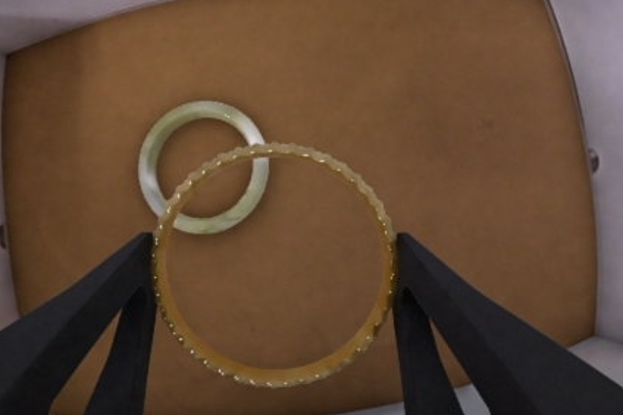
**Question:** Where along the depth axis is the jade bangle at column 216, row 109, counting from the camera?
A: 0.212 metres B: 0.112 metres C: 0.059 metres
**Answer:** A

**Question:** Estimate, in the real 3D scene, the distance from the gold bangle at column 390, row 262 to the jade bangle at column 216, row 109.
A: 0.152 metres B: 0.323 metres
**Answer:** A

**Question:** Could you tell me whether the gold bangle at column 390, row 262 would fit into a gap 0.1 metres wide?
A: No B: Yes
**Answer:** B

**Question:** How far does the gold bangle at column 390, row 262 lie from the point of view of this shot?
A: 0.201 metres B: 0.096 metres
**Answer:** B

